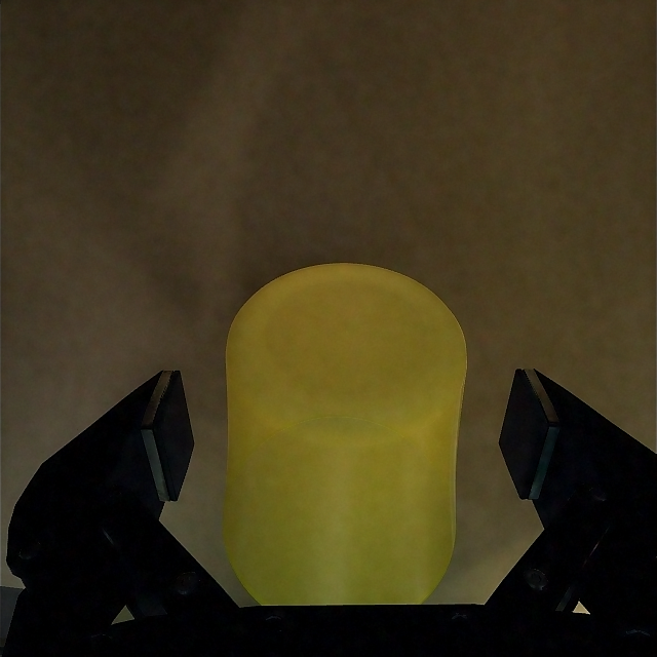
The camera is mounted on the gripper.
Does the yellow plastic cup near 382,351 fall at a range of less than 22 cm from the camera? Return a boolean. True
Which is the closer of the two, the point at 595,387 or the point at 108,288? The point at 108,288.
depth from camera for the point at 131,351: 15.5 cm.
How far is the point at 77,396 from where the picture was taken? 16.6 cm.
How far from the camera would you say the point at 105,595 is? 11.3 cm.
